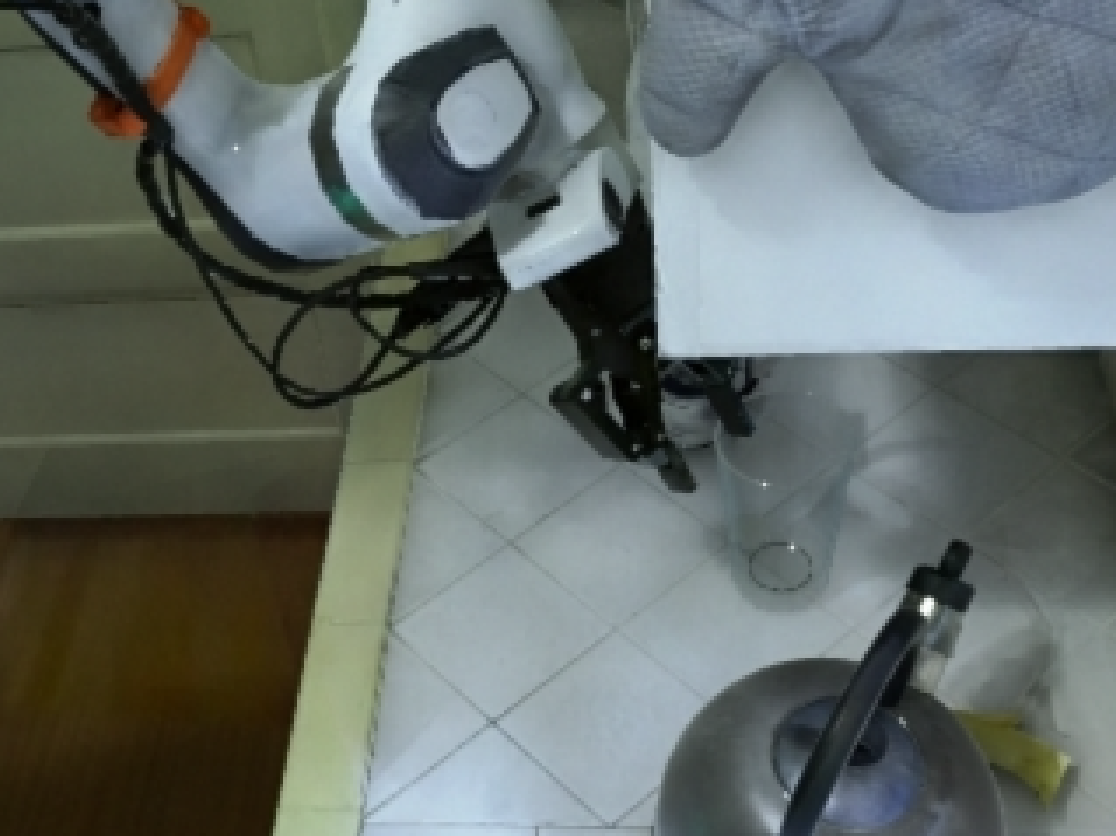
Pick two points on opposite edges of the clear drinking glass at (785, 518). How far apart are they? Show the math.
Actual size ≈ 15.0 cm
Endpoints: (785, 388), (785, 611)
Size in the image = 611 - 388 = 223 px
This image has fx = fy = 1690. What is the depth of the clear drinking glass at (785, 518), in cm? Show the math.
Distance from the camera = focal length * actual size / size in the image = 1690 * 15.0 / 223 = 113.7 cm
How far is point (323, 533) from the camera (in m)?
2.471
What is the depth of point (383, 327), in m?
1.380
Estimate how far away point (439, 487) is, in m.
1.247
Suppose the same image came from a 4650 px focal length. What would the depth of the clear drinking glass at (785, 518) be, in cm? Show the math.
Distance from the camera = focal length * actual size / size in the image = 4650 * 15.0 / 223 = 312.8 cm
